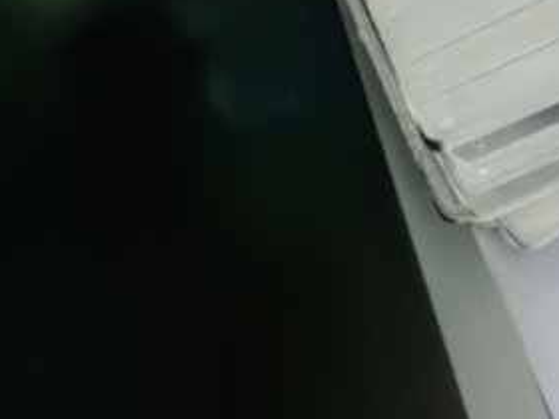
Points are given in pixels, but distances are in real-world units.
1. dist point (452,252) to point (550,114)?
About 13.0 cm
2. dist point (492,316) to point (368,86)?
About 17.6 cm
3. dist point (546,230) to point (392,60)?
About 12.1 cm
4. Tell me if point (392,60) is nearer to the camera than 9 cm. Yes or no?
No
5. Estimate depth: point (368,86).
About 33.9 cm
